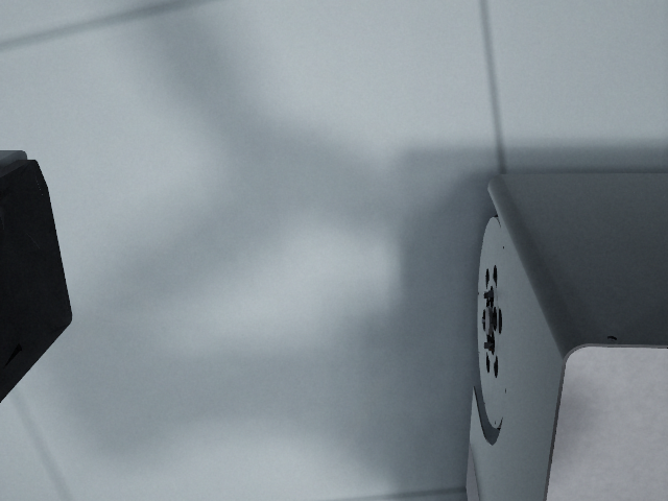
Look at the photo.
**Work out whether the surface at (556, 475) or the surface at (511, 455) is the more distant one.**
That's the surface at (511, 455).

**From where the camera is, is the surface at (607, 338) the more distant one compared to the surface at (503, 380)?**
No

**Quick one: the surface at (625, 237) nearer the lens than the surface at (580, 380)?**
No

**Could you estimate how far the surface at (578, 308) is from the camera?**
Close to 330 millimeters.

**Any idea how far the surface at (607, 338) is from the surface at (625, 237)?**
They're about 130 millimeters apart.

**Roughly how far is the surface at (556, 475) from the surface at (503, 380) in the actual scene?**
About 153 millimeters.

**Give an estimate of the distance between the surface at (511, 455) and the surface at (580, 380).**
Just about 143 millimeters.

